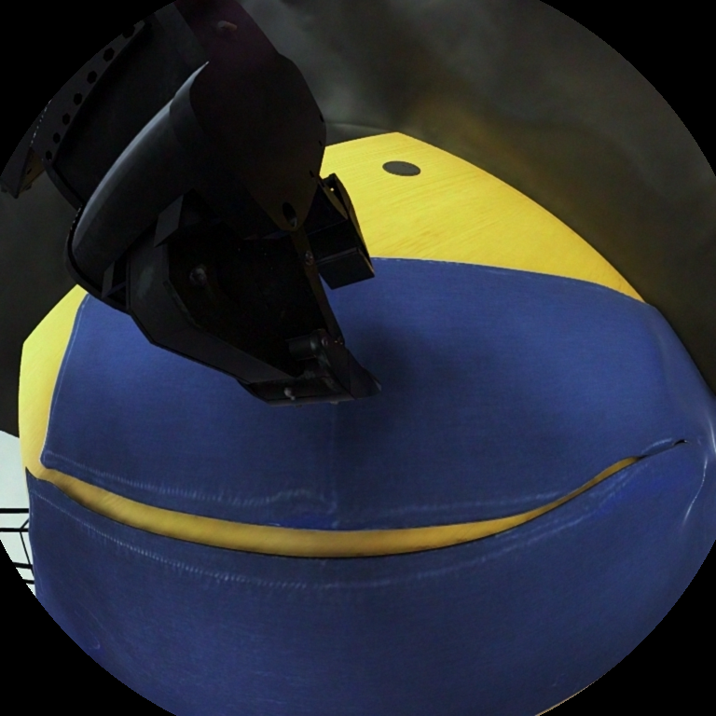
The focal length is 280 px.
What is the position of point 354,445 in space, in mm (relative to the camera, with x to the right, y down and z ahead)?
(-2, 52, 159)

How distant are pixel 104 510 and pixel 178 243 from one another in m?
0.248

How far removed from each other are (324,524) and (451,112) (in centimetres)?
59.9

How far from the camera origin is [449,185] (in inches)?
12.78

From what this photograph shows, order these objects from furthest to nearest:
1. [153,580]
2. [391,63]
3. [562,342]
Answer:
[391,63] → [562,342] → [153,580]

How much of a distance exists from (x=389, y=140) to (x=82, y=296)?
57.0 cm

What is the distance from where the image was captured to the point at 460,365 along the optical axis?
0.190 metres

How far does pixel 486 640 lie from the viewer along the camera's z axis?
9.9 cm

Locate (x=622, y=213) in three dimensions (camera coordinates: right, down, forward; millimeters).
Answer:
(353, -194, 210)

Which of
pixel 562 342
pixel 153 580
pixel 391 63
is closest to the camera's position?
pixel 153 580

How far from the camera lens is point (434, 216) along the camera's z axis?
0.283 metres

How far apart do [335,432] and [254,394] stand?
0.296ft

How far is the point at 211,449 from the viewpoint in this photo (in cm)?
16.0

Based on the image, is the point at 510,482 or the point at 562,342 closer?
the point at 510,482

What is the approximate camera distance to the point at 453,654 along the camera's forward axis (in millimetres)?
95

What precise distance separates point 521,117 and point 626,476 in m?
0.437

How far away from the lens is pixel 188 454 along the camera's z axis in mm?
157

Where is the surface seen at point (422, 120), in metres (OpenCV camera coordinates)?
(0.130, -0.474, 0.399)

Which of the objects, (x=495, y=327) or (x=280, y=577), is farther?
(x=495, y=327)

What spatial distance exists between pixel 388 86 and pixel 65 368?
2.221ft

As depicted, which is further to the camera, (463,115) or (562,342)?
(463,115)

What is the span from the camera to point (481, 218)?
11.33 inches

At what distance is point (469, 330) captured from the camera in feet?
0.668
